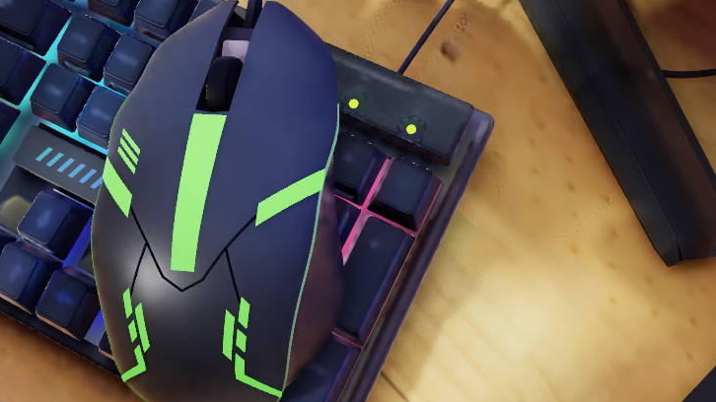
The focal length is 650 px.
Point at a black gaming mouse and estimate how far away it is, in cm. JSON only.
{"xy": [252, 155], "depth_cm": 16.6}
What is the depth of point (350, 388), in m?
0.201
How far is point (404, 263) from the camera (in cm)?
20.6
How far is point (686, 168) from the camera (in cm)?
21.8
